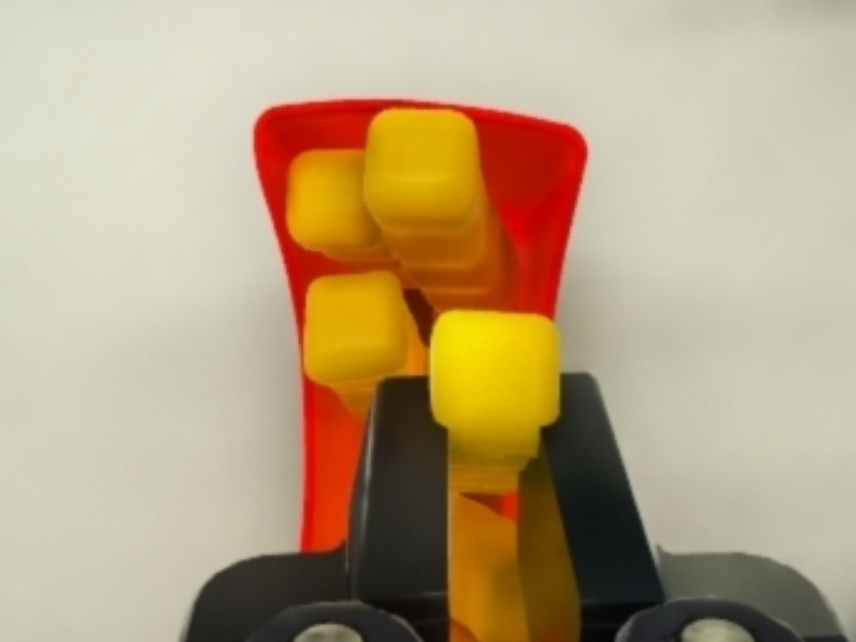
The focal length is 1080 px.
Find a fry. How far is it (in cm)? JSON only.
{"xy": [429, 153], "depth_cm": 11.0}
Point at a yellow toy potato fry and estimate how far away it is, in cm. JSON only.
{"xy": [498, 386], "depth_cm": 9.2}
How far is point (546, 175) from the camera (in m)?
0.13
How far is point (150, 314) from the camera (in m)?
0.19
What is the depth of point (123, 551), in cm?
19.0
